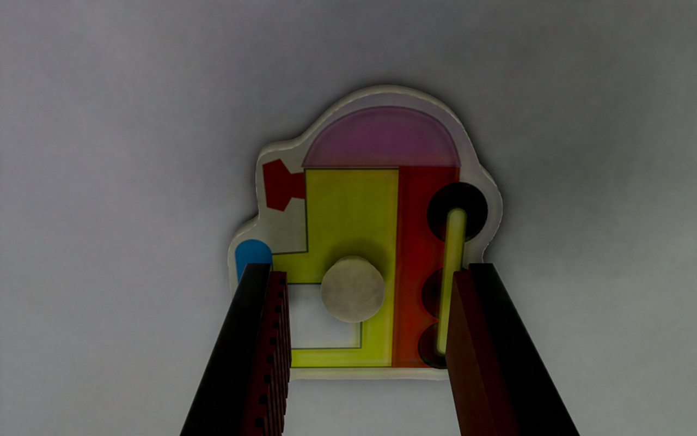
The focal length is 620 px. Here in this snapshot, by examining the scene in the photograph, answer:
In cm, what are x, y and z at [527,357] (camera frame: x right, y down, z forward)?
(2.7, 2.1, 9.1)

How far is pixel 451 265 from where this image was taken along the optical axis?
130mm

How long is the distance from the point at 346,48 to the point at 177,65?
31 mm

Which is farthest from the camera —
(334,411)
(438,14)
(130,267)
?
(334,411)

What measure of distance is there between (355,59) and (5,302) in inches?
3.77

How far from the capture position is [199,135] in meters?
0.12

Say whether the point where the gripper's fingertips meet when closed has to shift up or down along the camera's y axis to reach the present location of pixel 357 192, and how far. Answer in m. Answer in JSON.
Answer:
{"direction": "up", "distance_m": 0.025}

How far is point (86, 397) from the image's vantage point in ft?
0.50

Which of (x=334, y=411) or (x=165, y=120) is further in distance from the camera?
(x=334, y=411)

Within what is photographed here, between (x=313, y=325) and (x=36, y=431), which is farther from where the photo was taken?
(x=36, y=431)

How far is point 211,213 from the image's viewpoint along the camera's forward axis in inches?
5.06

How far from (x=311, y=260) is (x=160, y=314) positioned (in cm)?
4.0

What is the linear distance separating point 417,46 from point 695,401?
116 mm

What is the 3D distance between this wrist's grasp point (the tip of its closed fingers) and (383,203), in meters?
0.02

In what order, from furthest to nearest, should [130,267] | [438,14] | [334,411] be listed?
[334,411], [130,267], [438,14]

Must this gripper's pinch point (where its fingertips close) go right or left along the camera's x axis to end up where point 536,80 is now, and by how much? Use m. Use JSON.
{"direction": "right", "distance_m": 0.031}

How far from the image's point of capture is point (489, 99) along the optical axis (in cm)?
11.7

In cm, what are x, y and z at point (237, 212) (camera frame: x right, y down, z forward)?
(-2.3, -0.1, 12.9)

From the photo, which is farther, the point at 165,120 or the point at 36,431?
the point at 36,431

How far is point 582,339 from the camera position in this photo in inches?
5.73

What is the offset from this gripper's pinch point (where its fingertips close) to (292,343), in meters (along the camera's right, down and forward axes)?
(-0.017, 0.009, 0.022)

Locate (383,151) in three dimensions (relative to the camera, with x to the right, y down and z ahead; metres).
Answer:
(0.007, -0.013, 0.117)

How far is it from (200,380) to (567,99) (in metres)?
0.10

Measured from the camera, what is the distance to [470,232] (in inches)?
4.95

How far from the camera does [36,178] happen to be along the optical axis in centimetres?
12.4

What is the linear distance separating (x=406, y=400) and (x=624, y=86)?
0.09m

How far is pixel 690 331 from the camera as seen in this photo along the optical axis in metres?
0.14
